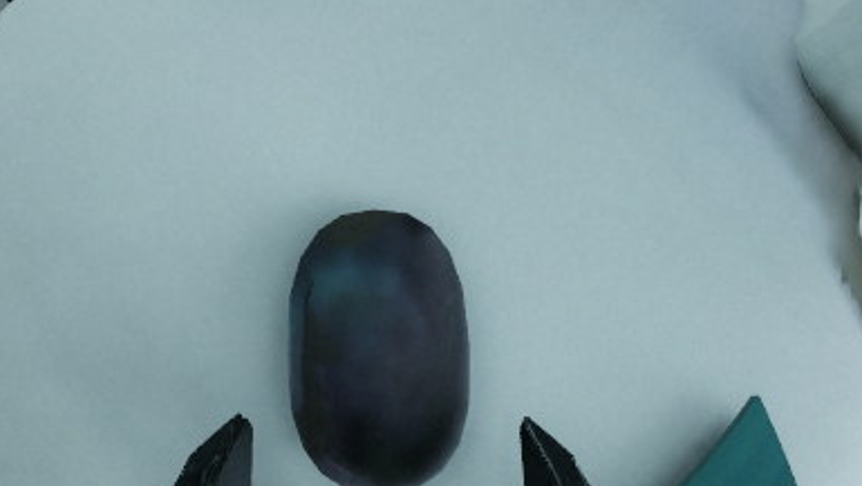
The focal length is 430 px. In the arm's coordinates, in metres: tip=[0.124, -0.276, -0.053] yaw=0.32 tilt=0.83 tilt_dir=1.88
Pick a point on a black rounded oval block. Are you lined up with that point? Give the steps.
Black rounded oval block: at (350, 332)
Where the gripper would land, going straight down: (383, 410)
Gap right in the picture ~ -0.010 m
Gap up in the picture ~ 0.028 m
Picture right, in the arm's axes = (cos(yaw), sin(yaw)) = (cos(0.32), sin(0.32)) = (0.949, 0.315)
Picture up, in the arm's axes = (-sin(yaw), cos(yaw)) = (-0.315, 0.949)
Move = gap right * picture right + gap up * picture up = -0.010 * (0.949, 0.315) + 0.028 * (-0.315, 0.949) = (-0.018, 0.023) m
Target = tip + move = (0.124, -0.276) + (-0.018, 0.023) = (0.106, -0.253) m
Distance to move = sqrt((-0.018)**2 + 0.023**2) = 0.029 m
Lined up (within 0.02 m)? 0.029 >= 0.02, so no
